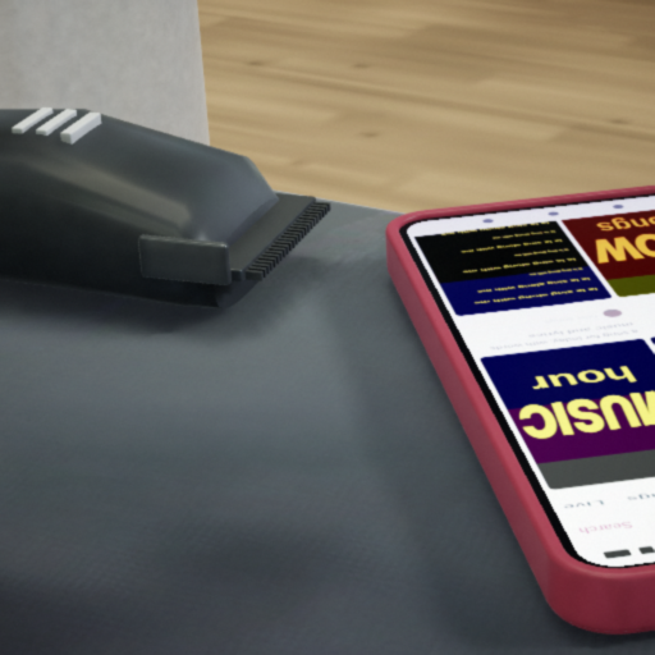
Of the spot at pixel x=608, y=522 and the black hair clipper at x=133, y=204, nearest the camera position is the spot at pixel x=608, y=522.
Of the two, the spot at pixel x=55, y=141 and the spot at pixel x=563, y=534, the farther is the spot at pixel x=55, y=141.
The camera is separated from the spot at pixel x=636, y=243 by 43 cm.
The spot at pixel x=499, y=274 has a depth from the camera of 42 cm.
